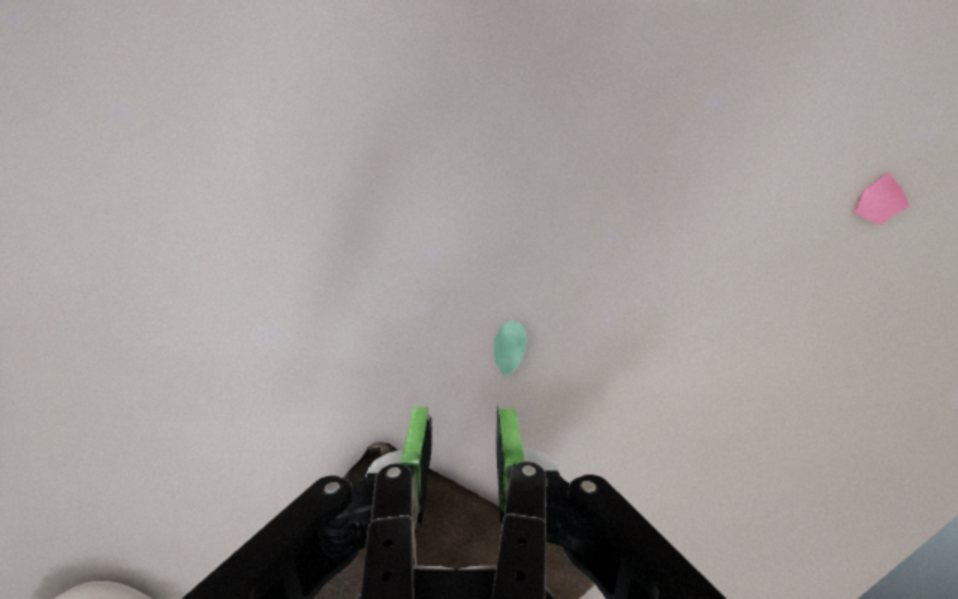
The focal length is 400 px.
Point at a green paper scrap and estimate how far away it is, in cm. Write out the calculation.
Location: (508, 361)
Edges: (510, 320), (510, 374)
Apparent span = 374 − 320 = 54 px
Physical span ≈ 2.9 cm
Depth = focal length × physical span ÷ apparent span = 400 × 2.9 ÷ 54 = 21.5 cm
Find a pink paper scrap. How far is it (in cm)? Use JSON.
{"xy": [873, 204], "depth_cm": 18.1}
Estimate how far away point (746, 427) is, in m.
0.219
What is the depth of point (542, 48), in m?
0.164
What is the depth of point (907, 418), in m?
0.217
